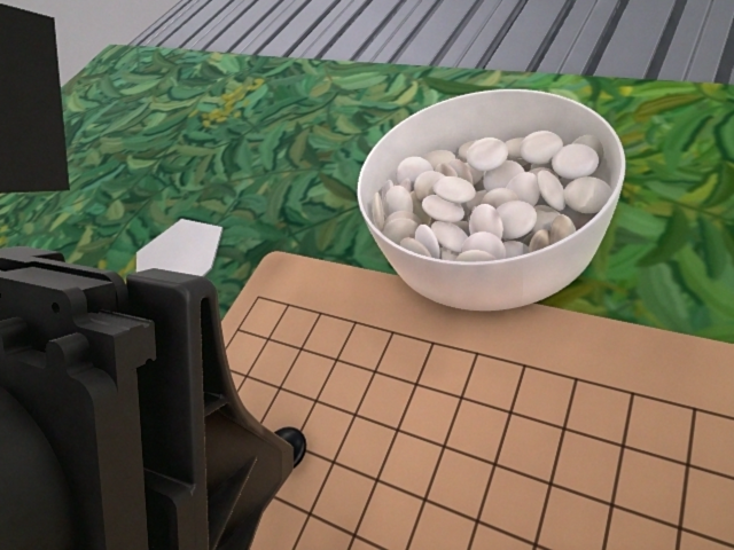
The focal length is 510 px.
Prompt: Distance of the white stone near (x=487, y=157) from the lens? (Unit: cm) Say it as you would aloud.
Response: twenty-seven centimetres

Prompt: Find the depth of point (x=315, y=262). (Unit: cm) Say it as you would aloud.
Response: thirty-one centimetres

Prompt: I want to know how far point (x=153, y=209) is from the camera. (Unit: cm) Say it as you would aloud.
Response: forty centimetres

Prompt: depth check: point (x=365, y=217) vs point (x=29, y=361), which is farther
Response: point (x=365, y=217)

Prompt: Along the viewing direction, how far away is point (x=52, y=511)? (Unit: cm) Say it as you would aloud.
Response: ten centimetres

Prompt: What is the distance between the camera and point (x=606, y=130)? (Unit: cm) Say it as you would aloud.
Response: twenty-five centimetres

